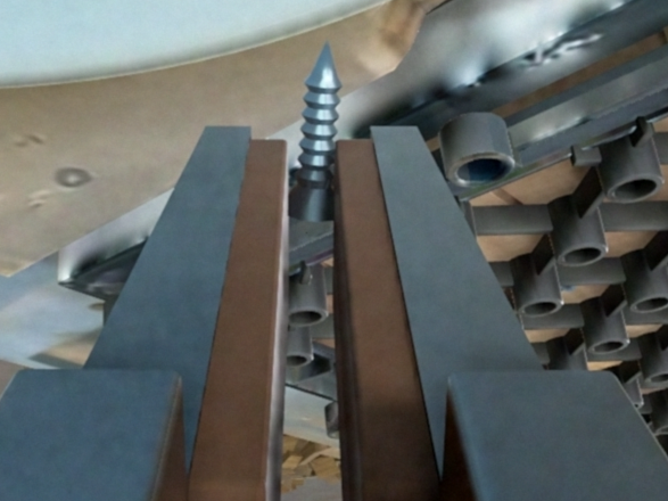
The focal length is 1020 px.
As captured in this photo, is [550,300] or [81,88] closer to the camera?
[81,88]

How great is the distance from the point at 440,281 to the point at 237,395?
0.049ft

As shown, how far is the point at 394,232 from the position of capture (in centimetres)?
6.2

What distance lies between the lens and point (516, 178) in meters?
0.21

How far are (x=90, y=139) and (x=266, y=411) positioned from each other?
17.2 cm

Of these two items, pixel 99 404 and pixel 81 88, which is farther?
pixel 81 88

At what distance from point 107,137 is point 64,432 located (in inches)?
7.10

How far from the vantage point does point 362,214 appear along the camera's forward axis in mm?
66

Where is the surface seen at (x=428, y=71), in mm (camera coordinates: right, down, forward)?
(18, -35, 198)

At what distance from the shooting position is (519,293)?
0.25m

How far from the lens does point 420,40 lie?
202 mm

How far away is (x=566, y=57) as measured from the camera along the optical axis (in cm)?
18.8

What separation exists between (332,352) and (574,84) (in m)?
0.13

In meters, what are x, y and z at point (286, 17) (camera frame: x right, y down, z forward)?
(-0.007, -0.032, 0.139)

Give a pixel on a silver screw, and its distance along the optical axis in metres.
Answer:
[318,197], 0.080 metres

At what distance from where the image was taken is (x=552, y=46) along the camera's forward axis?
7.26 inches

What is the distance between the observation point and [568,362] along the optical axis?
304 millimetres

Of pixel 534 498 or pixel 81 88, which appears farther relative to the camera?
pixel 81 88
